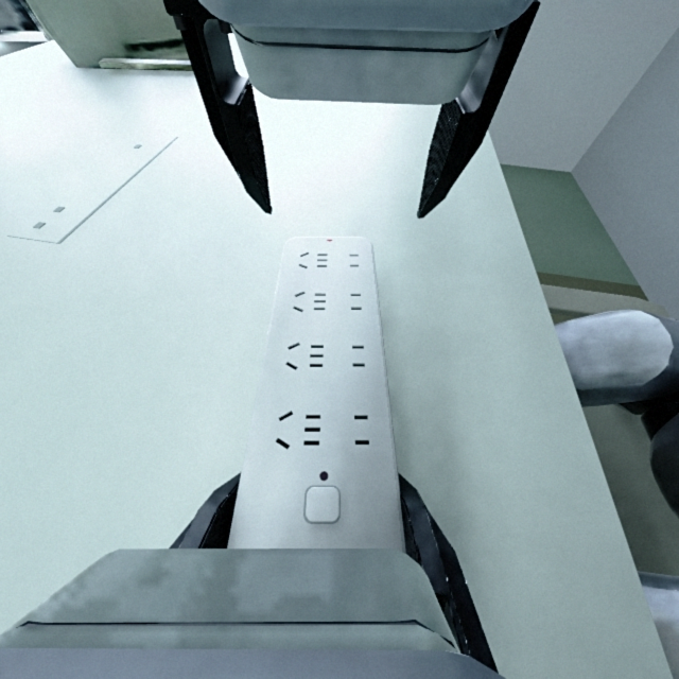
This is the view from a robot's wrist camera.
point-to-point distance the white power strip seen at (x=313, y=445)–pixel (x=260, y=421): 28 mm
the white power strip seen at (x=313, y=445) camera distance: 119 mm
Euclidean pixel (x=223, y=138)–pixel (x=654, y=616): 387 mm
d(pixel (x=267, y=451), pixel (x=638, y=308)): 565 mm
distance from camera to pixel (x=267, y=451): 116 mm
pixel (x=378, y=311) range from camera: 161 mm
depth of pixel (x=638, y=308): 392 mm
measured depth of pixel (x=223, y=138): 111 mm
